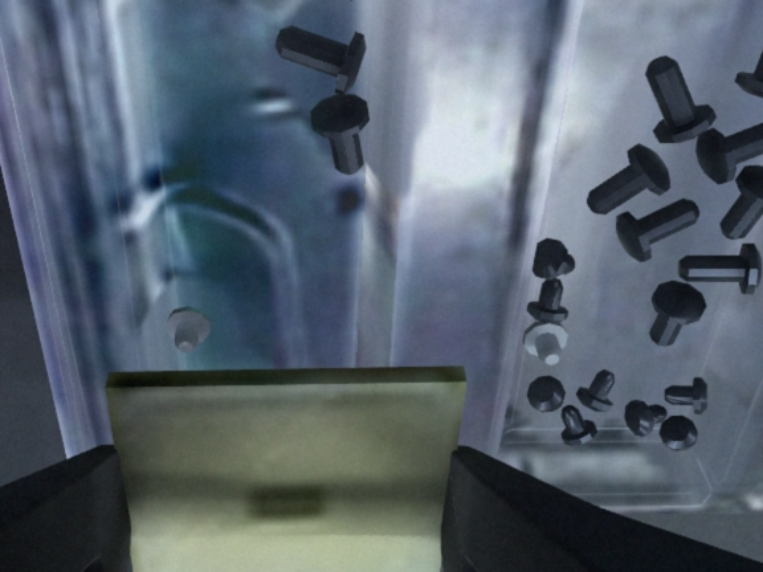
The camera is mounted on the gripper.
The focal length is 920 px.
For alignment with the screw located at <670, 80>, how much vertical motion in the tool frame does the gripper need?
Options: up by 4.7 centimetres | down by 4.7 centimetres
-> up by 4.7 centimetres
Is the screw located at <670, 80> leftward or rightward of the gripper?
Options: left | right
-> right
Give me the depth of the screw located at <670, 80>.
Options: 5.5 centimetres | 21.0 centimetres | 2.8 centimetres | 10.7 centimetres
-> 10.7 centimetres
